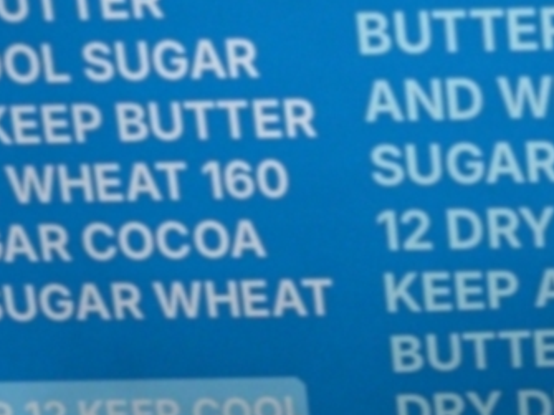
depth of point (480, 45)
Reply in plain English.
It's roughly 98mm from the lens.
Is the gap between the camera and point (50, 146) smaller than 200mm? Yes or no?
yes
Is point (303, 354) less than 50mm out from the lens? Yes or no?
no
Work out how far point (224, 240) is from the camera's viewpoint. Reply in plain English.
It's about 103mm away.
Estimate the distance between the camera and point (78, 276). Reply in plain English.
105mm.
In this photo, does point (468, 331) lie less than 220mm from the point the shot was taken from? Yes or no?
yes
Report the point-to-point distance between point (50, 146) and point (468, 331). Reply in plain English.
Roughly 42mm.
